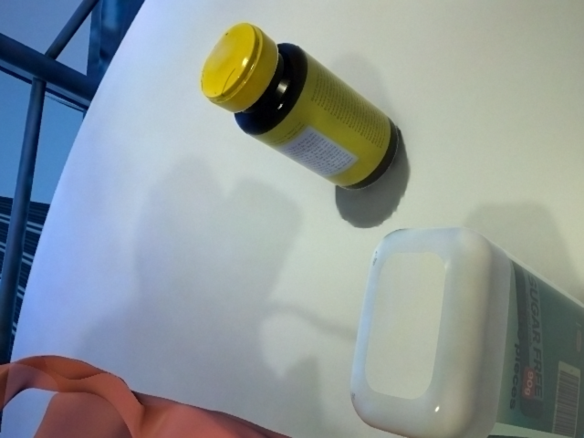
Euclidean the dark bottle near (292, 115)–the point at (227, 139): 7.6 inches
distant one of the dark bottle near (292, 115), the point at (204, 22): the point at (204, 22)
point-to-point distance the point at (119, 198)–the point at (574, 265): 17.3 inches
distance to the point at (227, 139) minus distance to the point at (371, 161): 5.7 inches
the point at (204, 22) ↔ the point at (308, 253) distance: 12.6 inches
farther of the point at (119, 198) and the point at (574, 265): the point at (119, 198)
